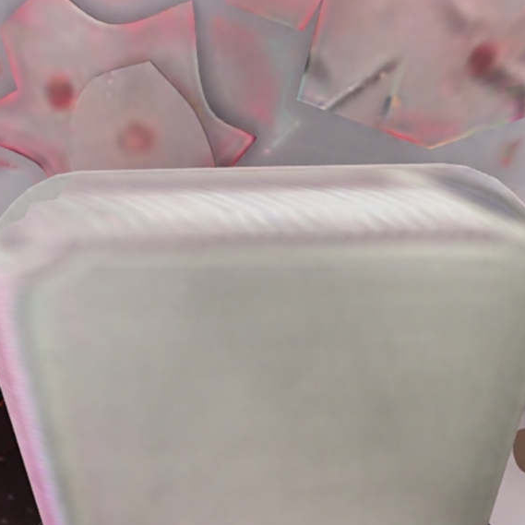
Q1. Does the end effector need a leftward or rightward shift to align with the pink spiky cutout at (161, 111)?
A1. Left, judging by the image.

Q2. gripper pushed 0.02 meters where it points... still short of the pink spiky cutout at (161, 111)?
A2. Yes.

